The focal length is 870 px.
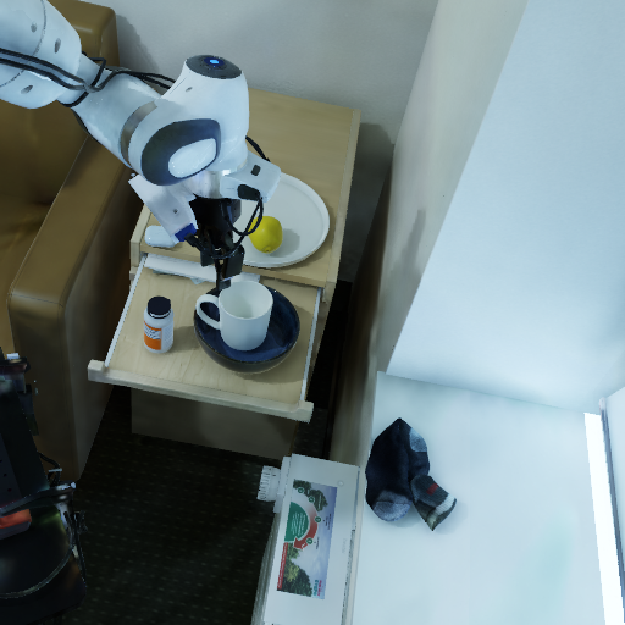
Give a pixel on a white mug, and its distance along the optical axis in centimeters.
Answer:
[248, 332], 147.5 centimeters

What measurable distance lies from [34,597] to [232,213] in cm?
58.4

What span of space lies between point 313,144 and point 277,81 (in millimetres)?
227

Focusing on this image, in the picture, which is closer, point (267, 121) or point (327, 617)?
point (327, 617)

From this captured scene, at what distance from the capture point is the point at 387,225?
190.0 cm

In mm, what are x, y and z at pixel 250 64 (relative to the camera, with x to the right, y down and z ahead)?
(-141, -567, 1980)

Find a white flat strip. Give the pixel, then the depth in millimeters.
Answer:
[210,275], 1628 millimeters

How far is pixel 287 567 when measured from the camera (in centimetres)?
138.6

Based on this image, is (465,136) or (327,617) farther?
(327,617)

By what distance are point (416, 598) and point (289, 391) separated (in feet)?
1.42

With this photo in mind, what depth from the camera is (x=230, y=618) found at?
6.329ft

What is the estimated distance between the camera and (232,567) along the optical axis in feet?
6.58

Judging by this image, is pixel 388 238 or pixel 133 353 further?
pixel 388 238

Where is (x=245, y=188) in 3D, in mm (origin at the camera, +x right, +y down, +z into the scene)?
(-88, -164, 1145)

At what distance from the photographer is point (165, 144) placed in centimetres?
102.2

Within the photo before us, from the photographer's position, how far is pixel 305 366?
5.063ft

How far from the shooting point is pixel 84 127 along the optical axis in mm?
1102

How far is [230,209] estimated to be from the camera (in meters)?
1.19

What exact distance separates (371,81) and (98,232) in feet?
2.37
